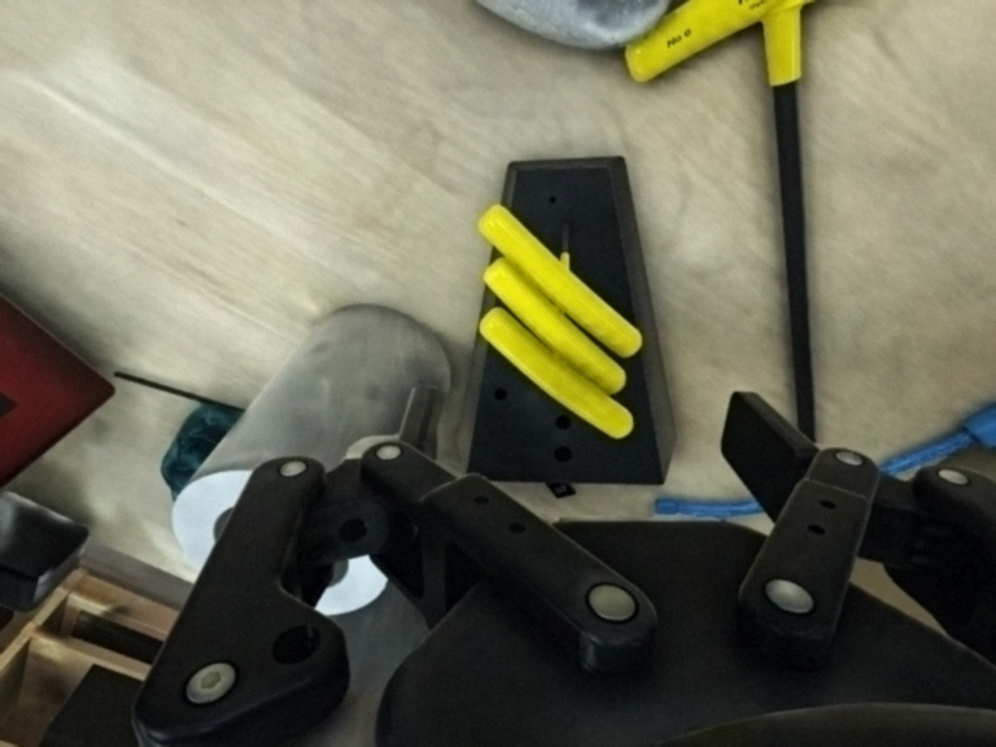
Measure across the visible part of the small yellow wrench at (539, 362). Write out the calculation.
Real span ≈ 7.8 cm
Endpoints: (484, 317), (627, 434)
Apparent span = sqrt((627 - 484)^2 + (434 - 317)^2) = 185 px
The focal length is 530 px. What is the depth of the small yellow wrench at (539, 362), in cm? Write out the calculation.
Depth = focal length * real span / apparent span = 530 * 7.8 / 185 = 22.3 cm
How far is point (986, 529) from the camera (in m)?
0.10
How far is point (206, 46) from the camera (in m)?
0.27
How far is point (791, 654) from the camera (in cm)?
6.8
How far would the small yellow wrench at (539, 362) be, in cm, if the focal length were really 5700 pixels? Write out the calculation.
Depth = focal length * real span / apparent span = 5700 * 7.8 / 185 = 240.3 cm
